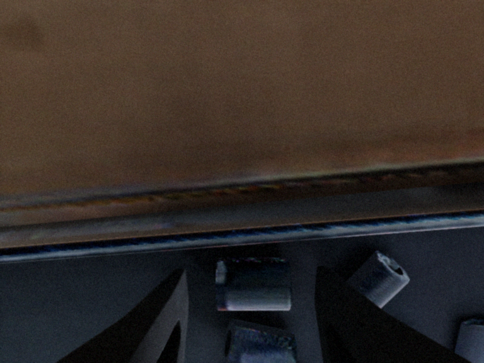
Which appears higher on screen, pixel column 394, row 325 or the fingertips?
the fingertips
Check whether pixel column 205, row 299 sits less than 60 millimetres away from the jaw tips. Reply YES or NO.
YES
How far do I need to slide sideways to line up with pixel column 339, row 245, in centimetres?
2.8 to the right
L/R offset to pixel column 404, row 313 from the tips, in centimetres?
5.4 to the right
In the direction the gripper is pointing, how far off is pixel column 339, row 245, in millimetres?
10
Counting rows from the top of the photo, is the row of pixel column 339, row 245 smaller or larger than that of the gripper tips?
smaller
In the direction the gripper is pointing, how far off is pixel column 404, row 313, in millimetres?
9
